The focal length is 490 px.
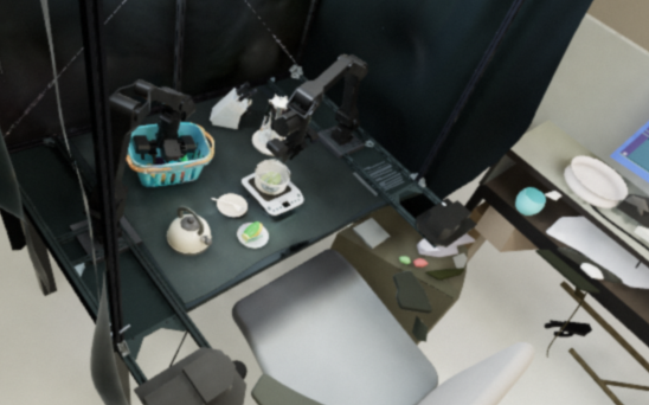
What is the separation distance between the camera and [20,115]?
1.459 meters

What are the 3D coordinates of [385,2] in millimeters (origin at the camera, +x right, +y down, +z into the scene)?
(215, -705, 1742)

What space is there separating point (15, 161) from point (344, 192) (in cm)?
104.3

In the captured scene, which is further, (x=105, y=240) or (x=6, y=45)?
(x=6, y=45)

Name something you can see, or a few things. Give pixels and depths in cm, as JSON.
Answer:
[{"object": "knife block", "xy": [224, 109], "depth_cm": 177.0}, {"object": "round turquoise container", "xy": [535, 200], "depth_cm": 198.8}, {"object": "white kitchen appliance", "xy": [291, 200], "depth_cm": 164.0}, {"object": "white bowl", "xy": [589, 173], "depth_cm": 187.7}]

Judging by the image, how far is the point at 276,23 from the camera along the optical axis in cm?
191.0

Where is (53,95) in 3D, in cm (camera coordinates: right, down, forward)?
(-81.4, -32.2, 148.7)

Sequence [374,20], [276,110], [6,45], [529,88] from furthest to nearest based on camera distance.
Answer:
[374,20] > [276,110] > [529,88] > [6,45]

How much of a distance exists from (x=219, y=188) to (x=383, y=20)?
0.854 meters

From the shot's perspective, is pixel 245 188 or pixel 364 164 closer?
pixel 245 188

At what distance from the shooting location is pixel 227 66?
1897 mm

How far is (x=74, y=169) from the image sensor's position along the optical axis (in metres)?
1.497

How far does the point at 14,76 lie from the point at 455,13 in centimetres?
130.7

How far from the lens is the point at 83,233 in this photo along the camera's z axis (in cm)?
136.2

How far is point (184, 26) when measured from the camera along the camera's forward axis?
1.602 meters

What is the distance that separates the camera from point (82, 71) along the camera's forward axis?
149.6 centimetres

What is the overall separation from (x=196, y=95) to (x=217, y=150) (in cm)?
29.9

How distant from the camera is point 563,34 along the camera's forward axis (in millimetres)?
1374
